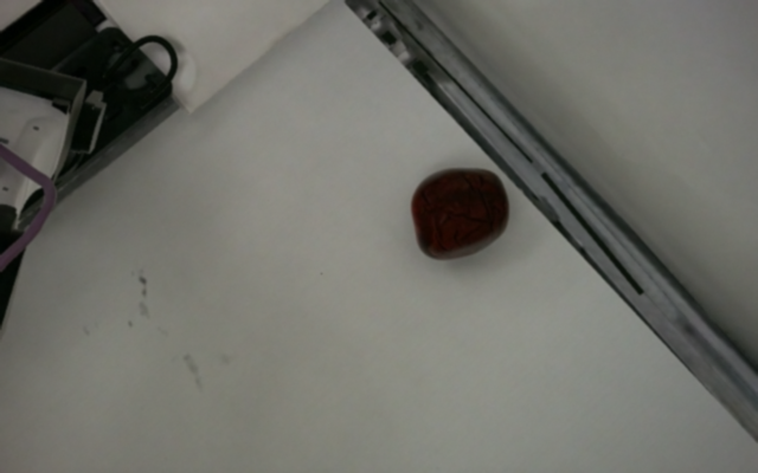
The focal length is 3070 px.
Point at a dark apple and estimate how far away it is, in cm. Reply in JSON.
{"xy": [463, 227], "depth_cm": 211.8}
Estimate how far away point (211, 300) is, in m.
2.146
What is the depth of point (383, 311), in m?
2.158
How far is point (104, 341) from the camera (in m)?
2.129
